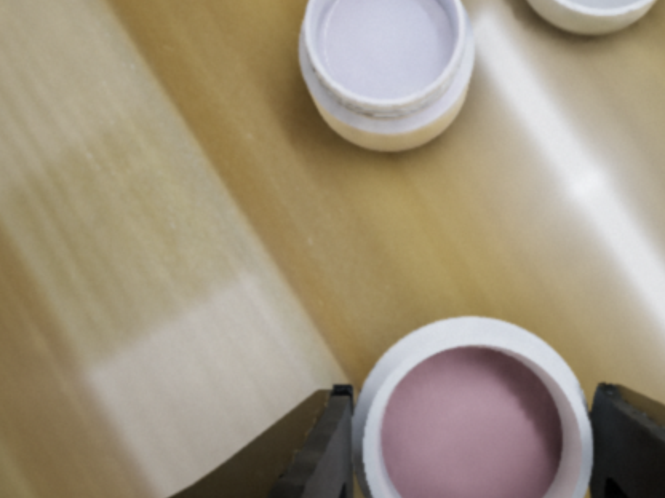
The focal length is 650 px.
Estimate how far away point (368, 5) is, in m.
0.12
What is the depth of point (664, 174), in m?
0.14
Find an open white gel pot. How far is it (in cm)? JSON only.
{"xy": [363, 63], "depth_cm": 12.4}
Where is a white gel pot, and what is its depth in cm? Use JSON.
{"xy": [480, 428], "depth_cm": 9.1}
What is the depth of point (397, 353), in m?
0.09
